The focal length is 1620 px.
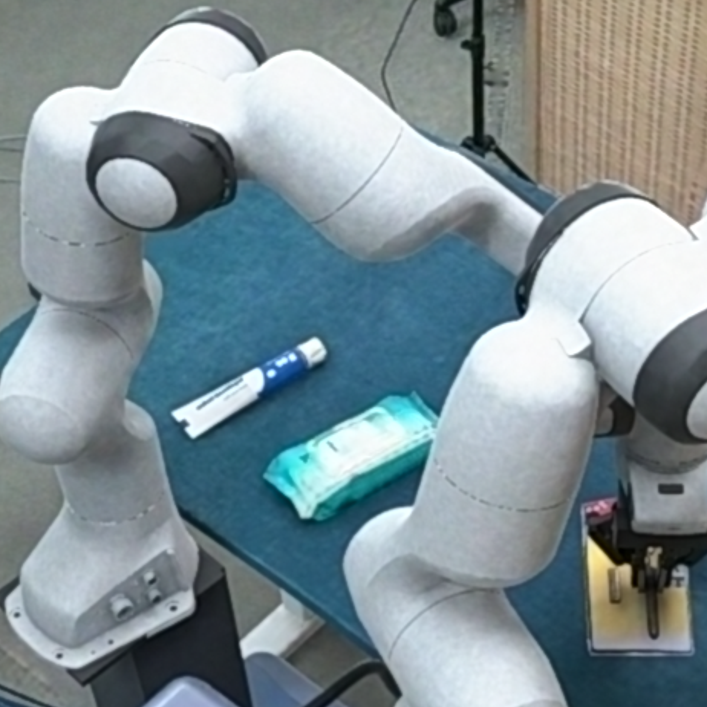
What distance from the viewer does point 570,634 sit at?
1698 mm

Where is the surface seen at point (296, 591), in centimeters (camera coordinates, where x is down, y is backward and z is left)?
(26.2, -177.5, 6.3)

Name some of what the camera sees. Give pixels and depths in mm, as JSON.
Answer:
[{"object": "black tripod", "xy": [479, 141], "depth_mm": 2917}, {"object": "green wet wipes pack", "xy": [348, 476], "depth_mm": 1835}]

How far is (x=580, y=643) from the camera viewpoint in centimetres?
168.9

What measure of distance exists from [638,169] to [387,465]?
136.3cm

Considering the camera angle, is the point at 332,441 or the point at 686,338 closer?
the point at 686,338

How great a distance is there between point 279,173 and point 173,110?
9.5 cm

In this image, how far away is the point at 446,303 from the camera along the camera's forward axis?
208.7 cm

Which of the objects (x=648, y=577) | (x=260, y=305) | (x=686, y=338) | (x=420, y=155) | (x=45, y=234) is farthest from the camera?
(x=260, y=305)

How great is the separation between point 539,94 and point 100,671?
1.80 m

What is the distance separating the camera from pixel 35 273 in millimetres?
1443

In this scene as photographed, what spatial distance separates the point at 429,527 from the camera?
1184 mm

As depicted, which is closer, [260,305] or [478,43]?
[260,305]

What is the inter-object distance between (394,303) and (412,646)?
0.90 meters

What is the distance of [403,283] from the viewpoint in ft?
6.96

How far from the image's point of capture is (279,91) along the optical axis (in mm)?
1258

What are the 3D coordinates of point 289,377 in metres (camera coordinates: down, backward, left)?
(0.029, -1.992, 0.078)

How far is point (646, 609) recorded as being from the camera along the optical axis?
1.55m
